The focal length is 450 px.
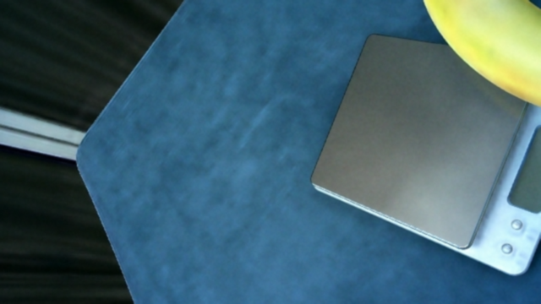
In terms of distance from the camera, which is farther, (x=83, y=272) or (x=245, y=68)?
(x=83, y=272)

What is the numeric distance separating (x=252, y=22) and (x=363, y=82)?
0.129 meters

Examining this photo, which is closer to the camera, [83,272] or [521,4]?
[521,4]

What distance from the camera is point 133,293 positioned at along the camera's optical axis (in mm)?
366

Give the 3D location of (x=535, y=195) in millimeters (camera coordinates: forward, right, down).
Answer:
(209, 124, 20)

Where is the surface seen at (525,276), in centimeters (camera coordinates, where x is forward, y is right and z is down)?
(21.2, 12.1, 5.9)

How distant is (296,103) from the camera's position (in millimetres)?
314

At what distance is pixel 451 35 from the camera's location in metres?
0.214

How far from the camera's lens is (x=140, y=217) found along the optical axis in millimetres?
382

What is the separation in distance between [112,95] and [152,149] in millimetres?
193

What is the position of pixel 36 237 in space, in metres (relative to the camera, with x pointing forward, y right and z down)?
(0.641, -0.335, 0.123)

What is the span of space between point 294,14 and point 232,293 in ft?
0.675

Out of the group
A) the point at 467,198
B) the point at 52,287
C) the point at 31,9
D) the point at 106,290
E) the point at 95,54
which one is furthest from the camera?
the point at 106,290

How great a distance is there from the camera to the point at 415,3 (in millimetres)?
278

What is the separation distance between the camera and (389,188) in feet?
0.796

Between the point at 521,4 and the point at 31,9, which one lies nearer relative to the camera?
the point at 521,4

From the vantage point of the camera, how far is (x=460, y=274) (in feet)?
0.749

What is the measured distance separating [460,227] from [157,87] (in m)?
0.289

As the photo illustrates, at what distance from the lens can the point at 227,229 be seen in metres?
0.323

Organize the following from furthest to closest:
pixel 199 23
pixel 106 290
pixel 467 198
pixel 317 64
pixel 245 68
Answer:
pixel 106 290 > pixel 199 23 > pixel 245 68 > pixel 317 64 > pixel 467 198

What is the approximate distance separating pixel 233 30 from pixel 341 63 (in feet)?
0.364

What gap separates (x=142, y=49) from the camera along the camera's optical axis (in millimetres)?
533

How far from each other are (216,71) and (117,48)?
20.4 centimetres
